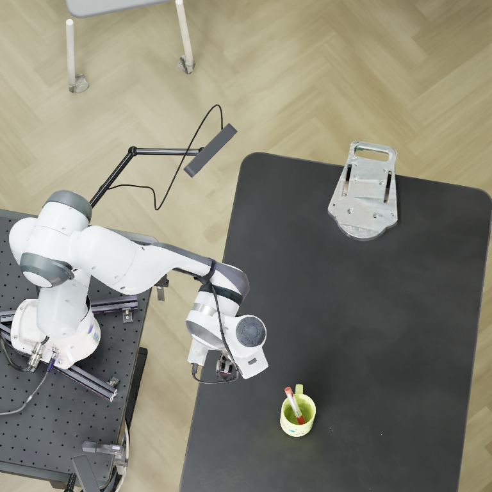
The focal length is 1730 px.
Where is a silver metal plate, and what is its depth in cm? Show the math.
Pixel: (359, 221)
Edges: (336, 186), (396, 197)
Apparent size = √((396 - 336)² + (197 - 186)²) = 61 px
True size ≈ 16.3 cm
Depth = focal length × true size / apparent size = 1730 × 16.3 / 61 = 462.3 cm
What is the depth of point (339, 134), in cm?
557.1
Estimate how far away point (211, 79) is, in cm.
563.6
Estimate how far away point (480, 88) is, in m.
5.649
